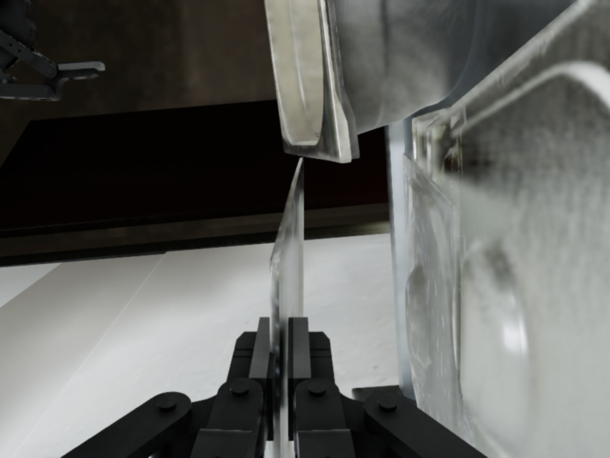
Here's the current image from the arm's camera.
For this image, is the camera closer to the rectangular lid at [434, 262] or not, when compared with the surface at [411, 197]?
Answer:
yes
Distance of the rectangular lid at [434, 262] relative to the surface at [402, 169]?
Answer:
approx. 10.3 inches
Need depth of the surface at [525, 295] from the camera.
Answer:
approx. 8.9 inches
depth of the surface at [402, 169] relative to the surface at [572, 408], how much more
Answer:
approx. 16.5 inches
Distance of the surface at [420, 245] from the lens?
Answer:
approx. 17.7 inches
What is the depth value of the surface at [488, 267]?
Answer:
approx. 10.0 inches
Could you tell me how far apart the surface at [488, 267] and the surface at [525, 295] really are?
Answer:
approx. 1.2 inches
